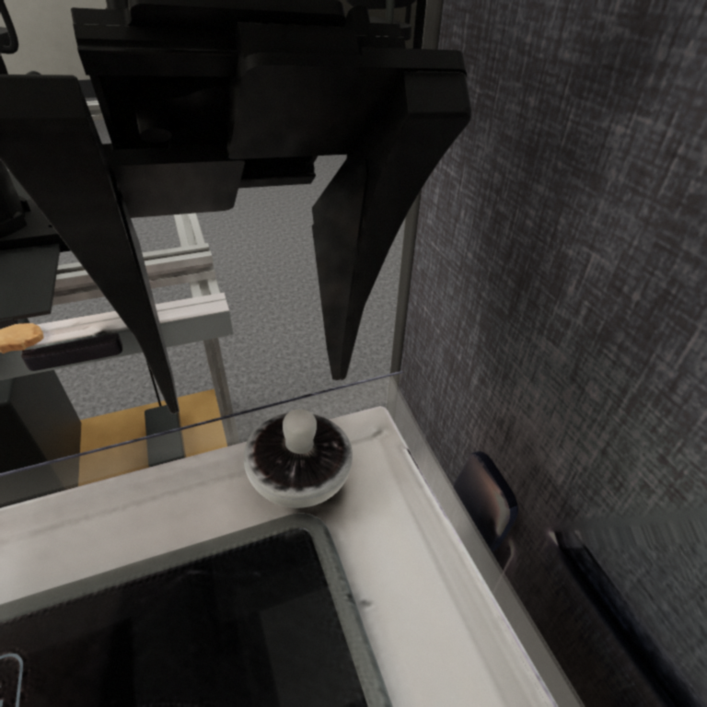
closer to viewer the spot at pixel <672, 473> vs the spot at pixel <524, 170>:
The spot at pixel <672, 473>.
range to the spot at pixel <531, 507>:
0.287 m.
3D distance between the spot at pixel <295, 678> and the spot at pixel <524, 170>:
0.227 m.
